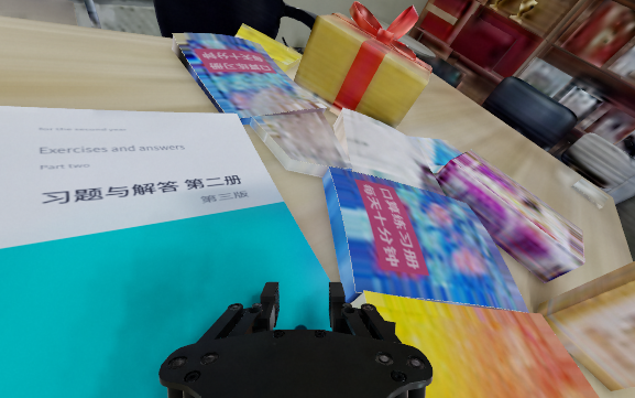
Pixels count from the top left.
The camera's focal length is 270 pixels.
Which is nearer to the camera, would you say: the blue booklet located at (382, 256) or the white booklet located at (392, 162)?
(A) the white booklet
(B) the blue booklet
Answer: (B) the blue booklet
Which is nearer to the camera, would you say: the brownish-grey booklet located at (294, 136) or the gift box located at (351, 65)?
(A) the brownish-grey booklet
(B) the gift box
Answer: (A) the brownish-grey booklet
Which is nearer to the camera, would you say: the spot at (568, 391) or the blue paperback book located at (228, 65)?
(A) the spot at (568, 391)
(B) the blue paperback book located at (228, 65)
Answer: (A) the spot at (568, 391)
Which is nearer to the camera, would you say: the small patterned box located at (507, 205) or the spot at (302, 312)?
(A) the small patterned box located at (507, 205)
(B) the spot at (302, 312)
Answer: (B) the spot at (302, 312)
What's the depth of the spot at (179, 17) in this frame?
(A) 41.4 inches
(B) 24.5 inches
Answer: (A) 41.4 inches
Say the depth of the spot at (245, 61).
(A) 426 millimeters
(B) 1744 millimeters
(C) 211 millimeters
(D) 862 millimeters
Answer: (A) 426 millimeters
